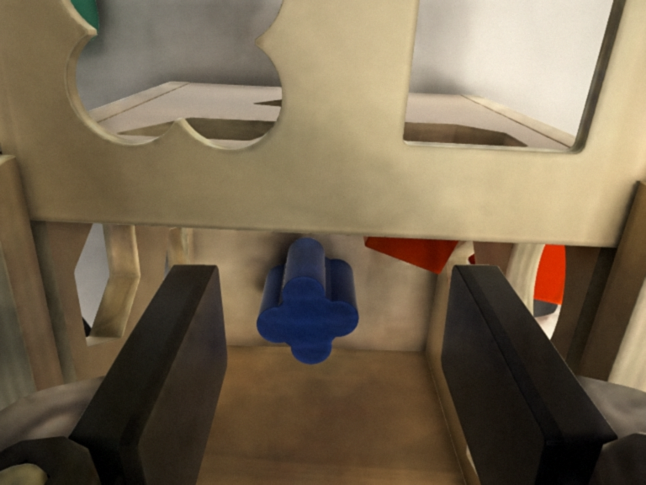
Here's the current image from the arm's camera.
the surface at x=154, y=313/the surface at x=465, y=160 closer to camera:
surface at x=154, y=313
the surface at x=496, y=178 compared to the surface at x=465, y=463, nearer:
surface at x=496, y=178
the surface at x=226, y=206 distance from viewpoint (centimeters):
9
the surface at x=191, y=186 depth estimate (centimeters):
9
